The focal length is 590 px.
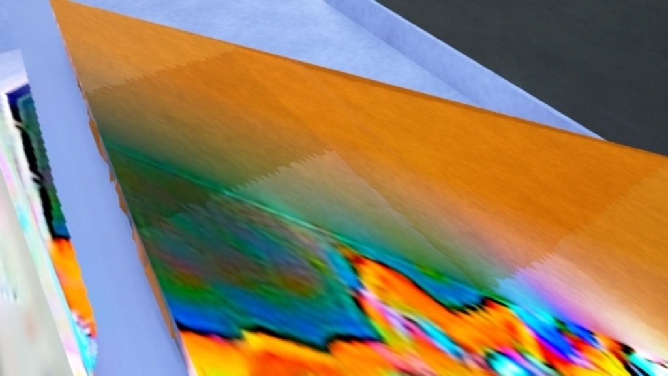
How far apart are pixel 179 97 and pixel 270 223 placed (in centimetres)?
12.9

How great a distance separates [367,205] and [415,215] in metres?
0.025

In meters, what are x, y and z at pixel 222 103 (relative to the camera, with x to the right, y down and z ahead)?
(-0.069, -0.052, 0.365)

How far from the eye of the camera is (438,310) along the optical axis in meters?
0.248

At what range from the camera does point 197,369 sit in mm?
223

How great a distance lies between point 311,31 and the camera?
0.546 metres

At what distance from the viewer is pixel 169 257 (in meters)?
0.265

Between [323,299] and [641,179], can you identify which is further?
[641,179]

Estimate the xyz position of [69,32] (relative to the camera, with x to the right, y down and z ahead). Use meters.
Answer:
(-0.192, -0.112, 0.427)

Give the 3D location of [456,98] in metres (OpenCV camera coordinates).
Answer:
(0.097, -0.070, 0.463)

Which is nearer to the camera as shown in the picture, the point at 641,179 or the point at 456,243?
the point at 456,243

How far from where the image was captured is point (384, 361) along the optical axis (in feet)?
0.747

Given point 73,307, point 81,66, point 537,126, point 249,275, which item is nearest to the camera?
point 249,275

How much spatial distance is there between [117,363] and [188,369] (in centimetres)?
4.5

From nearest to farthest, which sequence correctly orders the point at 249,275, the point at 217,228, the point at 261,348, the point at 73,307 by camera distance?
1. the point at 261,348
2. the point at 249,275
3. the point at 217,228
4. the point at 73,307

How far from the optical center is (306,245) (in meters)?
0.273

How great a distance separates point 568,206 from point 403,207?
0.089 m

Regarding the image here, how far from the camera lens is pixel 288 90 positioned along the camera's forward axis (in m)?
0.383

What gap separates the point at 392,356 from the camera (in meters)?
0.229

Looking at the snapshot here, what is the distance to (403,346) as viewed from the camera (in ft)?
0.763

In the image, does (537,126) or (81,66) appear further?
(81,66)

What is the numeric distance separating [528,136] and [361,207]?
0.127m

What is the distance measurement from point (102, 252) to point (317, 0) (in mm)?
363
